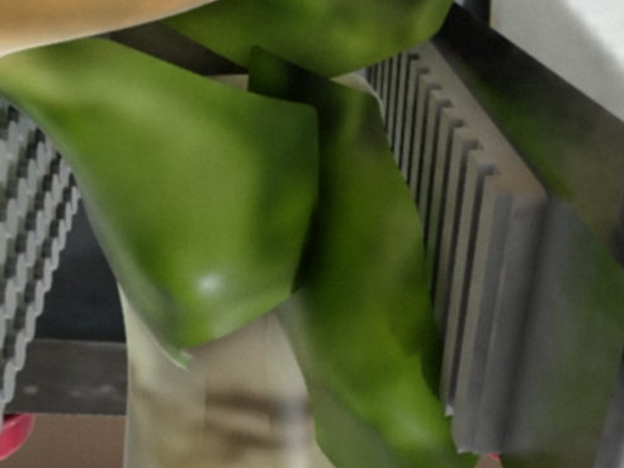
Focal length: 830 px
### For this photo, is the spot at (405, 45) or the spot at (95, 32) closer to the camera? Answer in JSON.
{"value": "spot at (95, 32)"}

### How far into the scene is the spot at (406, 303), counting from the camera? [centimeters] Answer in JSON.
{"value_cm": 6.6}

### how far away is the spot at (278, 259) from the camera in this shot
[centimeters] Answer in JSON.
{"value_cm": 6.8}

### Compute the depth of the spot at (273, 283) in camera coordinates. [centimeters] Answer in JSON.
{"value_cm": 6.9}

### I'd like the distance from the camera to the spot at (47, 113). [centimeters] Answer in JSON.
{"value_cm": 6.3}

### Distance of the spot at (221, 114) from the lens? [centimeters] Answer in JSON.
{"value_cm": 6.3}

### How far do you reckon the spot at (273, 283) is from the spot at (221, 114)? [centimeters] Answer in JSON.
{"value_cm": 1.5}

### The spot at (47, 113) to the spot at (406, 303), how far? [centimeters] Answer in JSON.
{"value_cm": 3.2}

